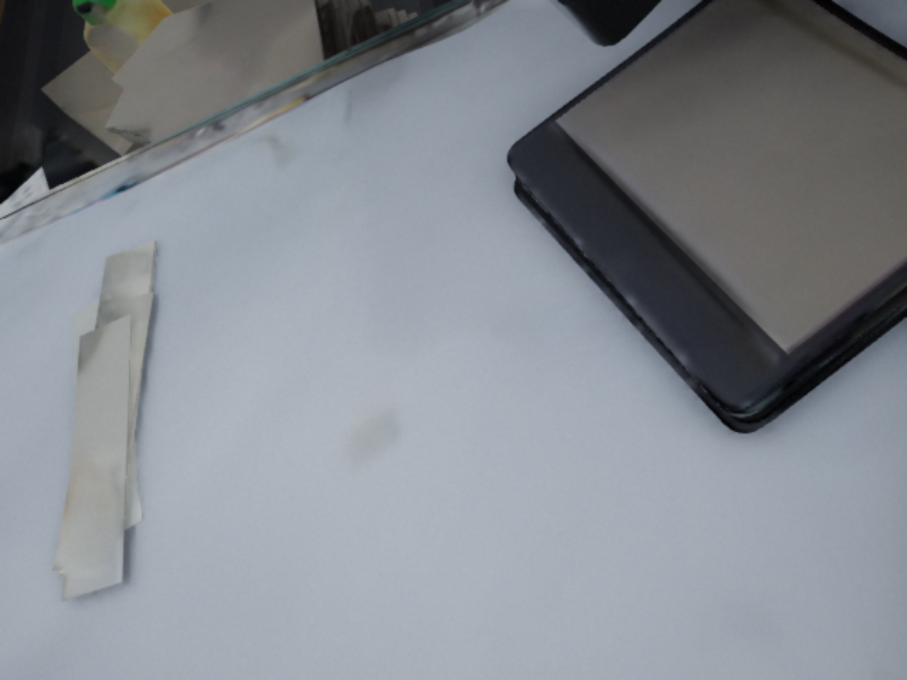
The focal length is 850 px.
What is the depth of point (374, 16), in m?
0.710
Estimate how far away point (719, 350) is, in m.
0.344
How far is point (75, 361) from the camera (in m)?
0.553
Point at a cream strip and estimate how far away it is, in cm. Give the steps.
Location: (111, 364)
Opposite edges: (91, 592), (110, 323)
Size in pixels = √((110 − 91)² + (592 − 323)²) = 270 px
Actual size ≈ 17.0 cm
Depth = focal length × actual size ÷ size in pixels = 850 × 17.0 ÷ 270 = 53.5 cm
